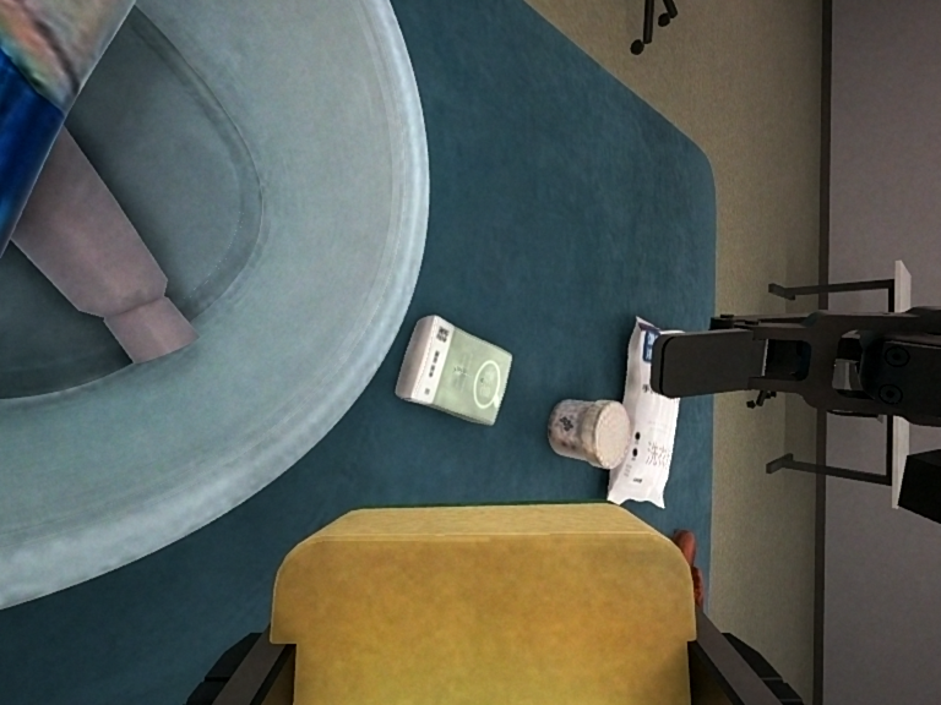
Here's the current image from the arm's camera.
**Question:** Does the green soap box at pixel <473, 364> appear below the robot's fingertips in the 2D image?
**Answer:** No.

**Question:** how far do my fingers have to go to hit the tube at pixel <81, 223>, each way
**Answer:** 0.140 metres left, 0.099 metres up, 0.075 metres forward.

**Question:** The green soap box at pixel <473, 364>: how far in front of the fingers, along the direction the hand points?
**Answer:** 0.204 metres.

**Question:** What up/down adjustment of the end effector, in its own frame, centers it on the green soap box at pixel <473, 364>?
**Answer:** 0.042 metres up.

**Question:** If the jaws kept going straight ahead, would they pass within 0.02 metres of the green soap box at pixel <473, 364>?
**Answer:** No.

